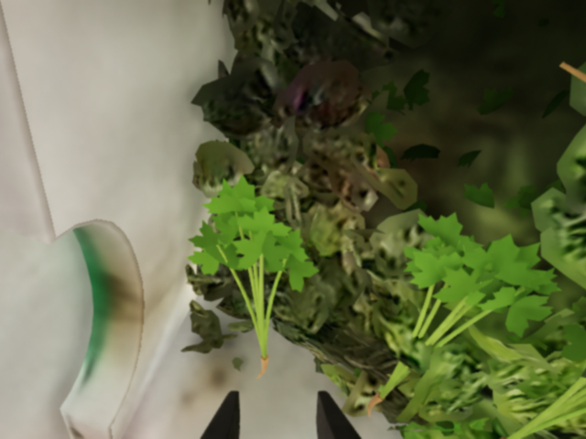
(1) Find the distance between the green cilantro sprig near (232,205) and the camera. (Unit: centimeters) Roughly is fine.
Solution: 13 cm
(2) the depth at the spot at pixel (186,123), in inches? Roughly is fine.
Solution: 6 in
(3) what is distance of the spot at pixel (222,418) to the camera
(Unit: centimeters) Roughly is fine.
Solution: 10 cm
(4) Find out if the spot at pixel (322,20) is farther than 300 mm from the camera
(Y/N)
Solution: N
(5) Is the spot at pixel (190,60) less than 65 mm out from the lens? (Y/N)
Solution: N
